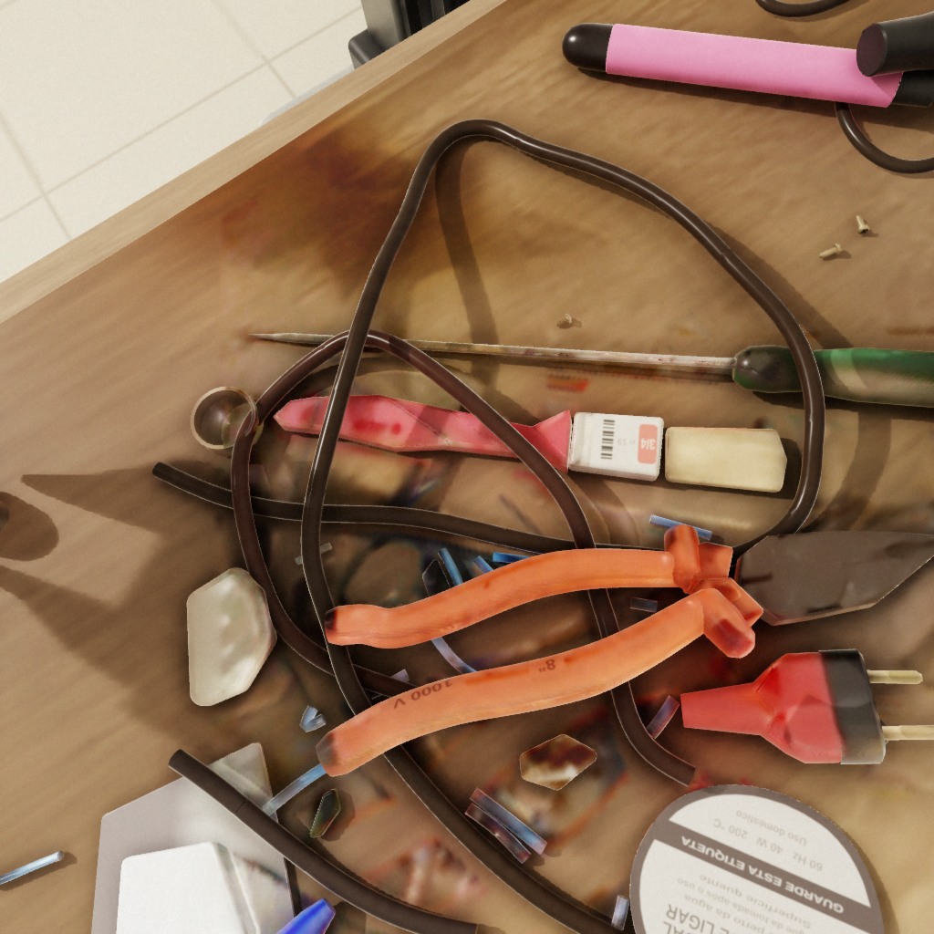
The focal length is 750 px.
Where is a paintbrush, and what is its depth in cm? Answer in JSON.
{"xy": [636, 434], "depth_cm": 27.2}
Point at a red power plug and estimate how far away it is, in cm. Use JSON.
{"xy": [785, 710], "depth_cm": 23.0}
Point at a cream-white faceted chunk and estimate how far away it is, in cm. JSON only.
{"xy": [247, 630], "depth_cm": 26.3}
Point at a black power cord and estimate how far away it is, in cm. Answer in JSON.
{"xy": [308, 510], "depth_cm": 25.7}
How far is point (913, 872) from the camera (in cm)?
23.2
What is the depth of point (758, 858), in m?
0.233
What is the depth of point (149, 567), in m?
0.284
